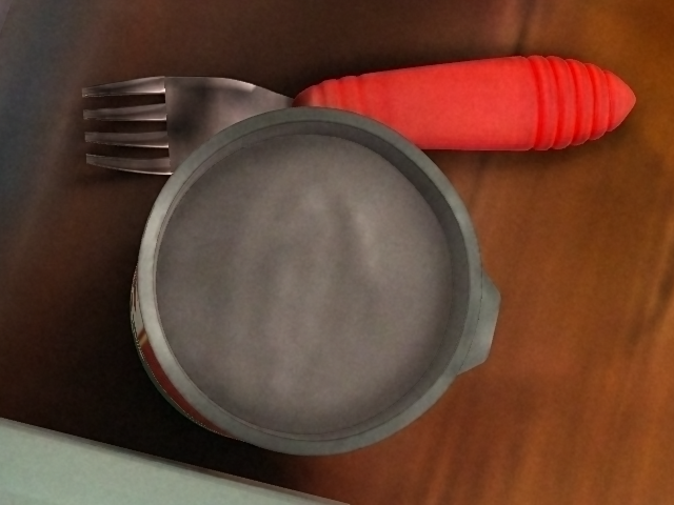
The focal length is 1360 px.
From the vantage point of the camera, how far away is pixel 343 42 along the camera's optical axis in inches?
12.99

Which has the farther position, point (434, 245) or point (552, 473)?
point (552, 473)

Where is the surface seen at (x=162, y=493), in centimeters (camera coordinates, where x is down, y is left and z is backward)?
(3.3, 2.4, -18.6)

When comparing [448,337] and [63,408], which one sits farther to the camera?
[63,408]

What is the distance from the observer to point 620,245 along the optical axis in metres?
0.34

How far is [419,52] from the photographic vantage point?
33.3 cm

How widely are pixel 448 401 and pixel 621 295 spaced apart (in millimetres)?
51

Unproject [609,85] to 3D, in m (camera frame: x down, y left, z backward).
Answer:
(-0.040, -0.065, -0.328)

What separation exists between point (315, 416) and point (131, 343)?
0.08m

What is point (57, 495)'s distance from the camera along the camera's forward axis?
0.18 meters

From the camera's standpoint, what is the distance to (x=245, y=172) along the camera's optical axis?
0.25 metres

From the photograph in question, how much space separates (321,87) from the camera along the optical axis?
31.7 cm

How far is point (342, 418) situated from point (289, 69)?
107 mm

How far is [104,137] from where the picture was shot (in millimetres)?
312

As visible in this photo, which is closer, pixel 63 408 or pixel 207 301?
pixel 207 301

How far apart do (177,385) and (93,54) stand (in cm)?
11.1

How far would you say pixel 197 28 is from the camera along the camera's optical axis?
1.063 feet
